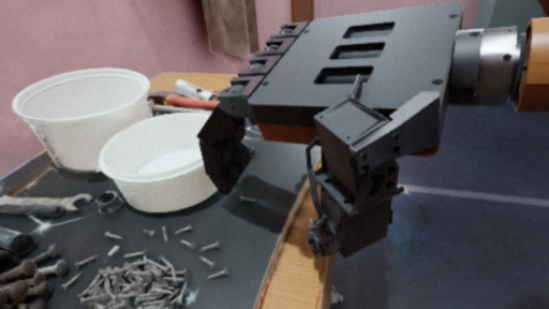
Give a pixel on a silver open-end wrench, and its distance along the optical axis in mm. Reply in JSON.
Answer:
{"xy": [69, 206], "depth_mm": 356}

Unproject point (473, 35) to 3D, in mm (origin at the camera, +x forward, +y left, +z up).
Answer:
(176, -112, 67)

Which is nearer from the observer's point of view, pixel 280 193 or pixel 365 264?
pixel 280 193

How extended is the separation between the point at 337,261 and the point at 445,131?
117.5cm

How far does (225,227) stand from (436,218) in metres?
1.232

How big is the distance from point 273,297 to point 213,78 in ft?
1.856

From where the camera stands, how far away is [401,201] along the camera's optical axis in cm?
139.8

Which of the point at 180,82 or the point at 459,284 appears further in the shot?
the point at 459,284

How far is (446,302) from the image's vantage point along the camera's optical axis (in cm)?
100.5

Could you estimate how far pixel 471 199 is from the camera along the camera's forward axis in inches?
54.34

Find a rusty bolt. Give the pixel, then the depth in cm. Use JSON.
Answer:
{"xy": [53, 249], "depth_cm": 29.7}

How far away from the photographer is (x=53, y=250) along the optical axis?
29.7 centimetres

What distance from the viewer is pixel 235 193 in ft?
1.191

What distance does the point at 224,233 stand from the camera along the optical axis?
1.031 ft

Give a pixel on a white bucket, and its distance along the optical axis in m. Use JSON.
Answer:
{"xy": [88, 96], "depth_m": 0.477}

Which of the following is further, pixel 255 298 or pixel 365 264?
pixel 365 264

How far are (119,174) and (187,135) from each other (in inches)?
5.25

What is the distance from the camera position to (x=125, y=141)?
0.397 metres

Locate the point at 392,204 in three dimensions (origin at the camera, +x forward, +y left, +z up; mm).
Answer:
(1385, -522, -220)

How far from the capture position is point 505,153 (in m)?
1.636
